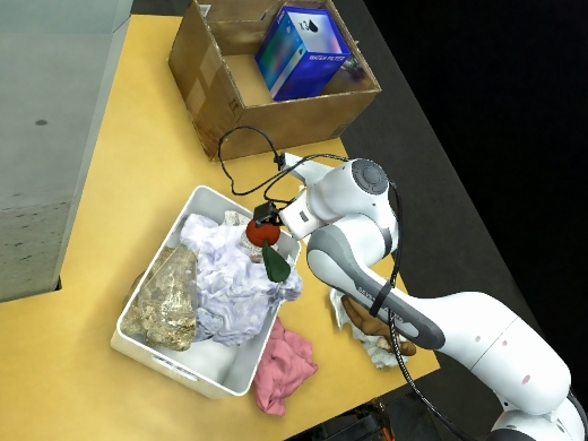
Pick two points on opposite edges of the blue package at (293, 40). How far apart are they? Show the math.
True size ≈ 29.3 cm
Endpoints: (279, 12), (319, 93)
Size in the image = √((319 − 279)² + (93 − 12)²) = 90 px
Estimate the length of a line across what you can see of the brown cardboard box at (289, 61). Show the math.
True size ≈ 54.5 cm
Endpoints: (176, 84), (358, 48)
Size in the image = √((358 − 176)² + (84 − 48)²) = 186 px
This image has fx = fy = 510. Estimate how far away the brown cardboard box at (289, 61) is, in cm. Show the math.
Depth = focal length × true size ÷ size in the image = 510 × 54.5 ÷ 186 = 149.4 cm
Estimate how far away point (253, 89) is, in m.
1.622
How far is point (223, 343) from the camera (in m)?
1.172
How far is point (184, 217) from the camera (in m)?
1.315
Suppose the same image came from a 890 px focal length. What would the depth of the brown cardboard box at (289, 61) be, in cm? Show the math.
Depth = focal length × true size ÷ size in the image = 890 × 54.5 ÷ 186 = 260.8 cm
